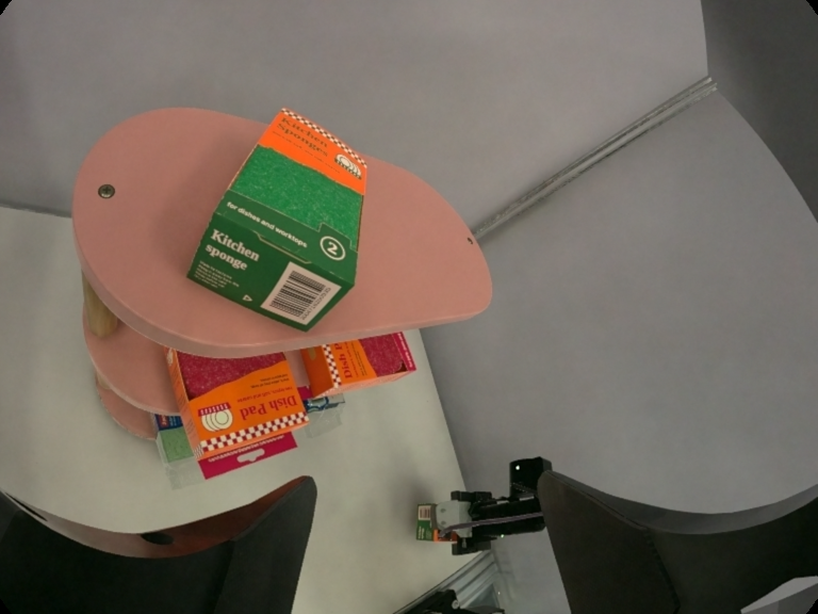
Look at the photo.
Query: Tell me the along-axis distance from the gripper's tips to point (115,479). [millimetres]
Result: 69 millimeters from the fingertips.
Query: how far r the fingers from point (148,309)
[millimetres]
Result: My estimate: 134 millimeters.
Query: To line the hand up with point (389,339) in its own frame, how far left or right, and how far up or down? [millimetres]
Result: It's 32 millimeters left and 134 millimeters down.
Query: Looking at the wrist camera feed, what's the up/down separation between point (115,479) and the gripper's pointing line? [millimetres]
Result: Just 214 millimeters down.
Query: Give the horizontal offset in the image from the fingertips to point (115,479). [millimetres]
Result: About 371 millimeters left, I think.
